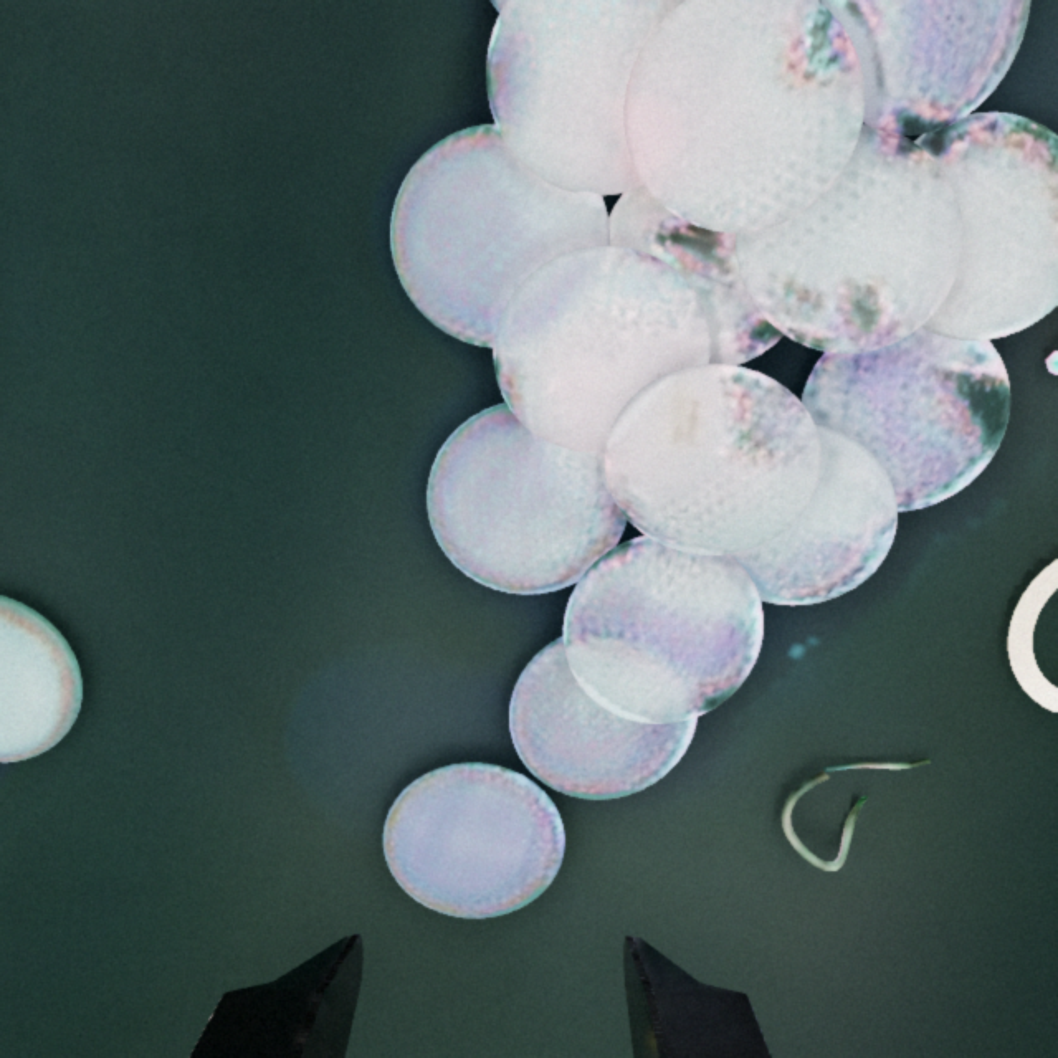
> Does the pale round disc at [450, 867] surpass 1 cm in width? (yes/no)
yes
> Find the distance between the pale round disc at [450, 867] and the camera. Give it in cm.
about 20.8 cm
